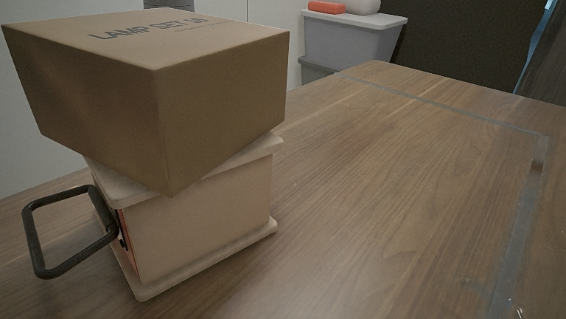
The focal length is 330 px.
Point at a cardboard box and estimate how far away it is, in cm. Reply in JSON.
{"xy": [96, 94], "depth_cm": 20.9}
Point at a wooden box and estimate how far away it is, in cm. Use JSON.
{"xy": [235, 195], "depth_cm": 29.9}
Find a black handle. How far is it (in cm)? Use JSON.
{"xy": [118, 223], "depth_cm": 26.6}
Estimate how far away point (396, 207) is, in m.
0.401
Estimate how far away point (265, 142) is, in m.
0.293
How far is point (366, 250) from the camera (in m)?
0.340
